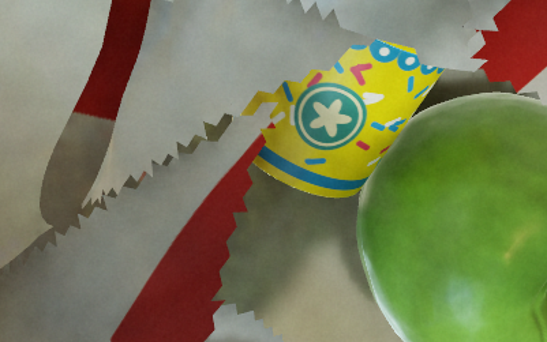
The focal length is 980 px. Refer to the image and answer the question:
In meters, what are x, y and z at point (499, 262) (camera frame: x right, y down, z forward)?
(0.052, 0.021, 0.225)

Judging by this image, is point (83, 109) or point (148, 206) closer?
point (148, 206)

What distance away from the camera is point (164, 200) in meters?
0.185

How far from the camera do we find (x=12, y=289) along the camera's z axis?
17.2cm

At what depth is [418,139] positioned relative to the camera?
250 millimetres

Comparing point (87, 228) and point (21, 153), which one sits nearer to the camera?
point (21, 153)

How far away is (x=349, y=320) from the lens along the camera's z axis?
292mm

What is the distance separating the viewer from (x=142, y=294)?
0.183 m

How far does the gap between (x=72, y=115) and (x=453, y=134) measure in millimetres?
94

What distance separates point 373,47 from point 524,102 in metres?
0.056

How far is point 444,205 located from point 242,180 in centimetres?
6.1

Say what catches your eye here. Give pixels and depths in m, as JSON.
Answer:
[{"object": "green toy fruit", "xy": [534, 271], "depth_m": 0.227}]

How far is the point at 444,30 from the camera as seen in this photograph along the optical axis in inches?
6.02

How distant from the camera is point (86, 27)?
0.128 metres

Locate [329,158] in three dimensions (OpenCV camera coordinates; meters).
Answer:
(0.013, -0.003, 0.229)

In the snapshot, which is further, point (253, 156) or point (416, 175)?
point (416, 175)

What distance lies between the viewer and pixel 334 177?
0.233m

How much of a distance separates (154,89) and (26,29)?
0.036m
